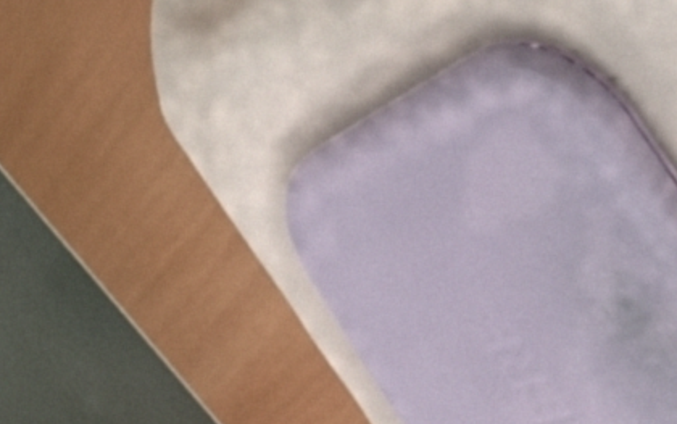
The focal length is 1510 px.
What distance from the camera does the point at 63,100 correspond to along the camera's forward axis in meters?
0.357

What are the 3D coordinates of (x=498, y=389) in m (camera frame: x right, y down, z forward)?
(0.021, 0.024, 0.201)

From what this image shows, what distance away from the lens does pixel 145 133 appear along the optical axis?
343 mm

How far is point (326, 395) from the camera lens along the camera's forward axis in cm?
35.2

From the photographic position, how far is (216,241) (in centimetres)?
34.8

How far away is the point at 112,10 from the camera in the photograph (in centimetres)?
32.9

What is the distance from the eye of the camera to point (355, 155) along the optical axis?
7.77 inches

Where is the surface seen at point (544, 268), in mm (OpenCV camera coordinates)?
(25, 7, 183)

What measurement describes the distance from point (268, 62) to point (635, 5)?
5.8cm

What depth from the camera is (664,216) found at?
16.8 cm

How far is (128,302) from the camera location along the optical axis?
38.4cm

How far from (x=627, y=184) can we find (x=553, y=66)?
16mm

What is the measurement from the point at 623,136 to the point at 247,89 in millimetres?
63

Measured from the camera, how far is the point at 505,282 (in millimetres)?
189

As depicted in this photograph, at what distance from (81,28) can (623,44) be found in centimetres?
19.2

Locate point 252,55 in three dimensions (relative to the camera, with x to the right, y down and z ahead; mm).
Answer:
(-12, -21, 208)
